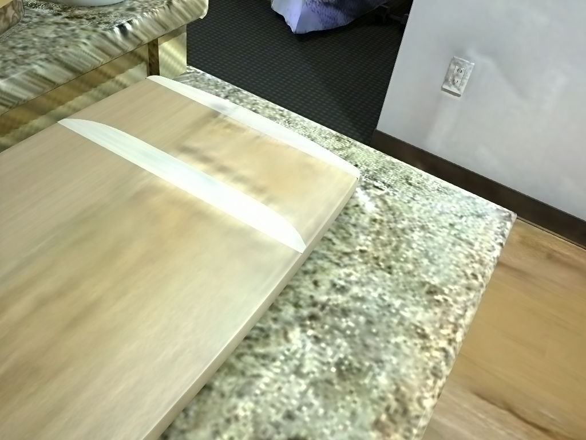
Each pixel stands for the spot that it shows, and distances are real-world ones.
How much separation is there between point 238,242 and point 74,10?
34.2cm

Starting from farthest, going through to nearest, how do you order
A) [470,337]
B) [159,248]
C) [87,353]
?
1. [470,337]
2. [159,248]
3. [87,353]

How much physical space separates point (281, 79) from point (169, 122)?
1.853 metres

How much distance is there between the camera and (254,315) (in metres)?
0.463

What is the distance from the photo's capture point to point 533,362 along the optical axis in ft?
4.949

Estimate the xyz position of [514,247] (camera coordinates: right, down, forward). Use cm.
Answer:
(76.3, 9.4, 183.7)

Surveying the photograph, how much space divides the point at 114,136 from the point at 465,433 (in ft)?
3.768

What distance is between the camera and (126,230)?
1.665ft

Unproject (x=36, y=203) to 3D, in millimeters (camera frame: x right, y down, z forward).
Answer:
(-248, -16, 516)

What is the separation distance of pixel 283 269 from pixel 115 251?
15.4 cm

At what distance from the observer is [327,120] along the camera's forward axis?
2228mm

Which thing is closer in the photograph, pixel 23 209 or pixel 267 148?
pixel 23 209

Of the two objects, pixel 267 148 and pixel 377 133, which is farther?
pixel 377 133

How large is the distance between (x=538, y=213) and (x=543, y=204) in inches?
1.69

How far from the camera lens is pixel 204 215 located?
1.754ft

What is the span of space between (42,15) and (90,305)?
35.0cm

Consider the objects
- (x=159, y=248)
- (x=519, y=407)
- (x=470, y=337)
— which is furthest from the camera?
(x=470, y=337)

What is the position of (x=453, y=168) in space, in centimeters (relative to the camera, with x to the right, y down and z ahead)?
(59.2, -19.1, 196.8)

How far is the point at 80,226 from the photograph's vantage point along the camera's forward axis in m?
0.504

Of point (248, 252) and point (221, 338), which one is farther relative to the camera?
point (248, 252)

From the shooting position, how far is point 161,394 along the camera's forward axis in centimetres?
39.7

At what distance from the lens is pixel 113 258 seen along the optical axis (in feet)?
1.578

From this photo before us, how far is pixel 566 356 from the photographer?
153.9 cm
